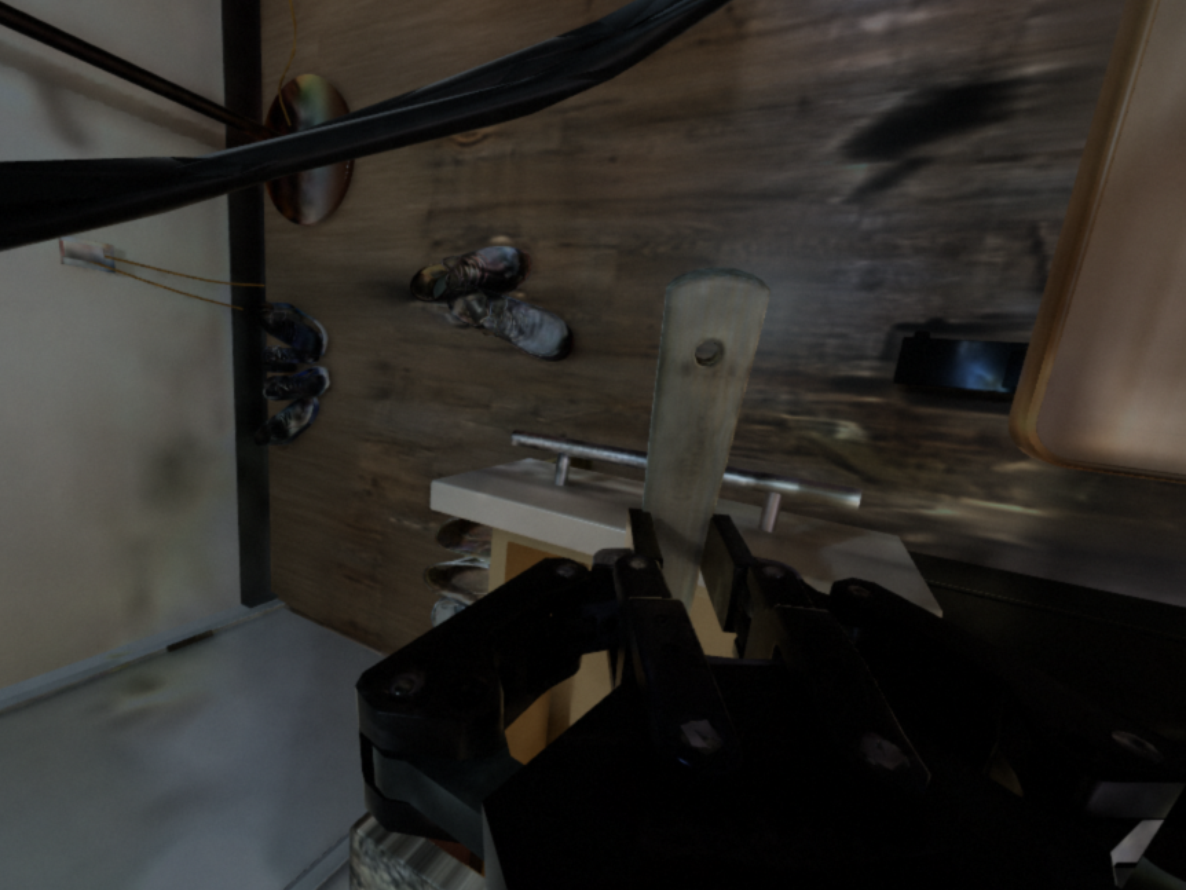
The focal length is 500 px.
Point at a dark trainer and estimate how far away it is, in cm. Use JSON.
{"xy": [275, 322], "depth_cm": 146.2}
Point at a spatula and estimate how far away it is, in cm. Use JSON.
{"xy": [688, 460], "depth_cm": 15.3}
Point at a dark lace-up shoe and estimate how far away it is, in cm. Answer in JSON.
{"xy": [431, 278], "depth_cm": 124.9}
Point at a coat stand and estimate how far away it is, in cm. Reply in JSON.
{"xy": [326, 101], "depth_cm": 135.2}
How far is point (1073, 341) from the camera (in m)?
0.20
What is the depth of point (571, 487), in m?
0.31
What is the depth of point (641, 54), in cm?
8.6
